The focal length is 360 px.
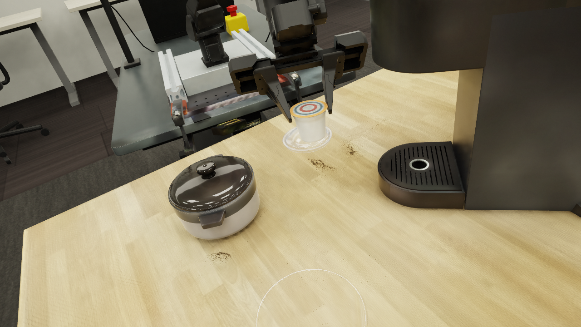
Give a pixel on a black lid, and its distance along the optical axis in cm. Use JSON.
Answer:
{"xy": [224, 173], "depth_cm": 49.9}

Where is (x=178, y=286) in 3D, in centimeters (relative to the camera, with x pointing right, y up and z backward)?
(-14.1, -15.4, -44.8)

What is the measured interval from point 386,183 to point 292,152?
0.674 ft

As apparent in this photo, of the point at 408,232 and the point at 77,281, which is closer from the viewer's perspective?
the point at 408,232

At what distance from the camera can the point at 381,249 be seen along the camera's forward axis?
439 mm

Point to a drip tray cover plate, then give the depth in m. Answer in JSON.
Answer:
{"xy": [391, 153], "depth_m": 0.540}

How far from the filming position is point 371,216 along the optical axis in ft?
1.59

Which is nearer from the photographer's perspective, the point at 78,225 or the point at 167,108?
the point at 78,225

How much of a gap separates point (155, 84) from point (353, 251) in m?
0.83

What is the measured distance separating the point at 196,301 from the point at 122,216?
238mm

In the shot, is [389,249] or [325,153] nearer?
[389,249]

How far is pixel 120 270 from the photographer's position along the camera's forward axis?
488mm

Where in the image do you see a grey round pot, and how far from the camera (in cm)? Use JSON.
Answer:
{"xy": [248, 208], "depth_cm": 49.6}

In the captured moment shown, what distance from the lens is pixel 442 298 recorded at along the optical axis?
1.227 feet

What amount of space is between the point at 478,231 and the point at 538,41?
0.728ft

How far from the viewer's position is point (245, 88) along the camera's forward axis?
51.9cm

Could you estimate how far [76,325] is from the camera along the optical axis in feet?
1.40

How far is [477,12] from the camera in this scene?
325mm

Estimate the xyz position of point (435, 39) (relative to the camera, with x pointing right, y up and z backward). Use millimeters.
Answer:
(140, 120, -346)

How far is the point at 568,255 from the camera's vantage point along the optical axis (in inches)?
15.28
